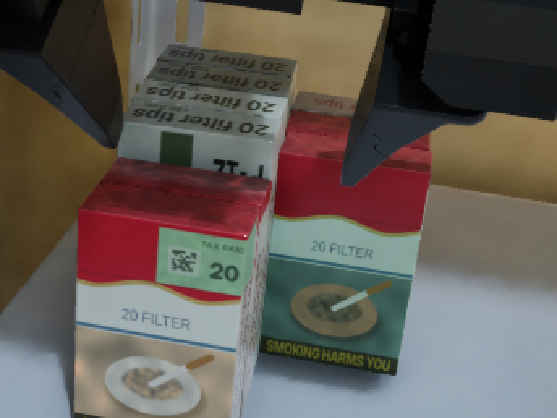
In this picture, how far from the camera is the white pack located at (259, 106)?
41.8 cm

If I'm looking through this camera, how far away is the surface at (57, 200)?
70.1 cm

closest to cam between the surface at (335, 114) and the surface at (203, 23)?
the surface at (335, 114)

Taking 40 cm as the threshold, is the surface at (475, 169) beyond it from the camera? Reply YES or NO.
YES

So how far away from us is the surface at (115, 394) in this picture?
38.4 cm

How far back from the lens is the surface at (67, 378)?
42.3 cm

Say how far the surface at (335, 114) is from the white pack located at (259, 106).
4.8 cm

